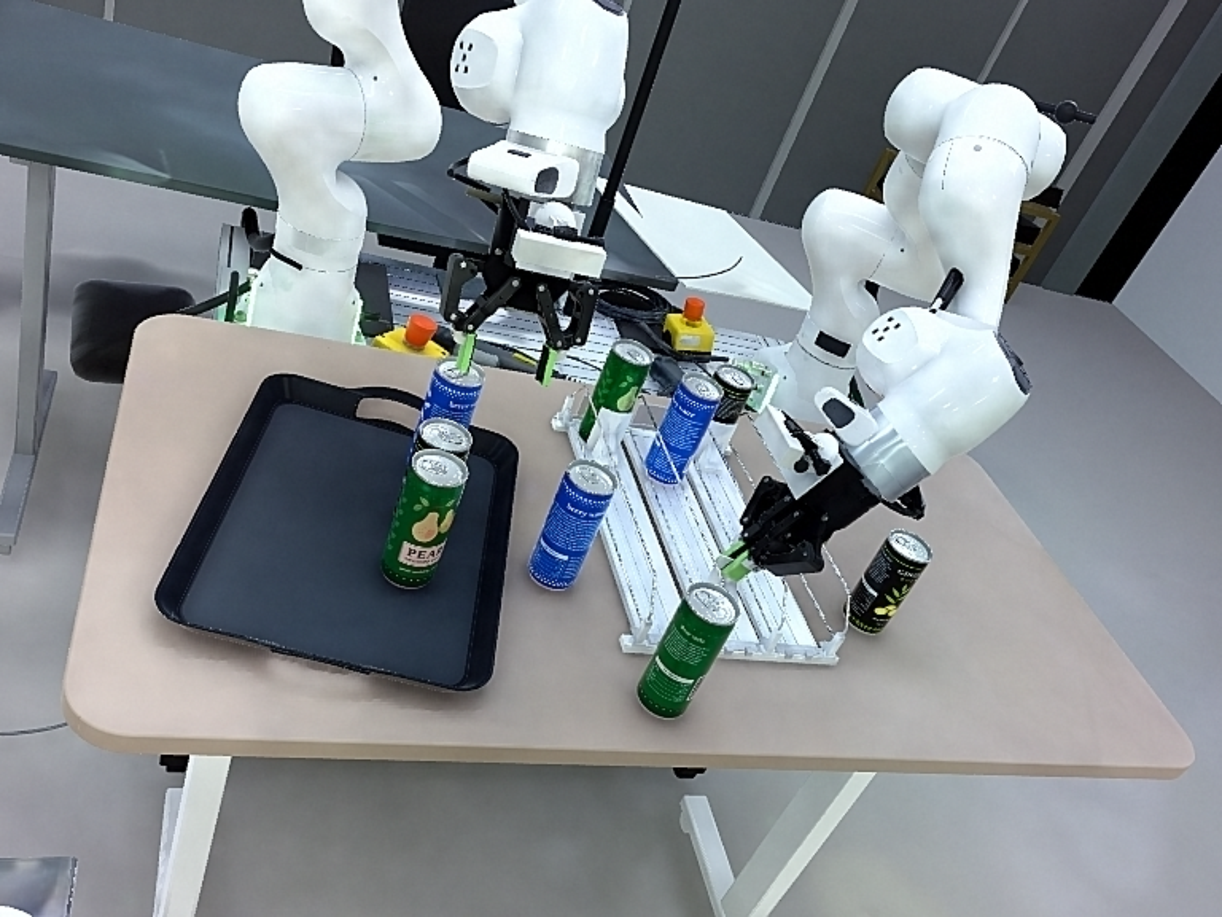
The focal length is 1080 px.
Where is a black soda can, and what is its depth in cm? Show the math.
Position in the image: (869, 618)
Edge pixels: (855, 628), (917, 535)
Span in the image = sqrt((917 - 855)^2 + (628 - 535)^2) = 112 px
Actual span: about 12.6 cm
Distance from the camera = focal length * actual span / span in the image = 1080 * 12.6 / 112 = 121.5 cm
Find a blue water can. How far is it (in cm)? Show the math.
Position in the image: (572, 505)
Edge pixels: (545, 587), (598, 463)
Span in the image = sqrt((598 - 545)^2 + (587 - 463)^2) = 135 px
Actual span: about 13.7 cm
Distance from the camera = focal length * actual span / span in the image = 1080 * 13.7 / 135 = 109.6 cm
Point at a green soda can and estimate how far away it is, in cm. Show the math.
Position in the image: (414, 559)
Edge pixels: (400, 587), (445, 451)
Span in the image = sqrt((445 - 400)^2 + (587 - 451)^2) = 143 px
Actual span: about 13.6 cm
Distance from the camera = focal length * actual span / span in the image = 1080 * 13.6 / 143 = 102.7 cm
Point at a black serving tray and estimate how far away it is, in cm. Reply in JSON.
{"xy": [284, 499], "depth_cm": 105.6}
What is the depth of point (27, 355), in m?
2.012
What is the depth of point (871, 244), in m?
1.597
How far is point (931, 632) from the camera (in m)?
1.260
